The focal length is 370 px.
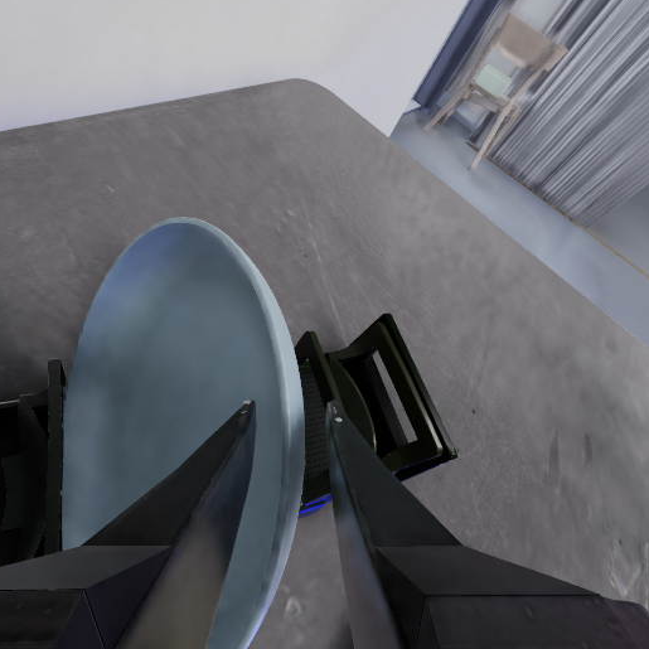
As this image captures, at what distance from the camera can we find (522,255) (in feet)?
1.959

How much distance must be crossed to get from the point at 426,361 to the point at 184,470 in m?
0.344

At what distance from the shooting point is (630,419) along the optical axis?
48.1 centimetres

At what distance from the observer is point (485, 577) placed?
5.1 cm

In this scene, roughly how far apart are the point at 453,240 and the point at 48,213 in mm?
490

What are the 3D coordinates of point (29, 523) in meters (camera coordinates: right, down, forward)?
(-0.157, 0.105, 0.196)

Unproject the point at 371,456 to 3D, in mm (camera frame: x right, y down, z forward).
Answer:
(11, 31, 90)

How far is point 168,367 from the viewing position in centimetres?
20.2

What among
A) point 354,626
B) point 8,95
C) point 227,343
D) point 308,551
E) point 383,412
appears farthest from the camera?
point 8,95

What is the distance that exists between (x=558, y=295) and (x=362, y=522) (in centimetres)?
61.6

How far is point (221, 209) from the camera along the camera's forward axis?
39.6 centimetres

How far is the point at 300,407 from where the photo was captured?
119 millimetres

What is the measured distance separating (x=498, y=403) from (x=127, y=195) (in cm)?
43.9

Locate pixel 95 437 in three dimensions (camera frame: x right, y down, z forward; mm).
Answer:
(-145, 71, 231)

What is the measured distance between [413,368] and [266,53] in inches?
21.14

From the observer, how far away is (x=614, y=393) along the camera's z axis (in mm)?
495

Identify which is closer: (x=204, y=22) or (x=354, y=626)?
(x=354, y=626)

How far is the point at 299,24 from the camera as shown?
54.7cm

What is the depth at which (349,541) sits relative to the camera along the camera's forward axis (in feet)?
0.265

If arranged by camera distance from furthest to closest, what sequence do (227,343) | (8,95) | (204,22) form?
(204,22) > (8,95) > (227,343)

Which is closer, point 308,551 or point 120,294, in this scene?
point 120,294

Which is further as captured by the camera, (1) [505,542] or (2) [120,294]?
(1) [505,542]

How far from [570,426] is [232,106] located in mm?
592
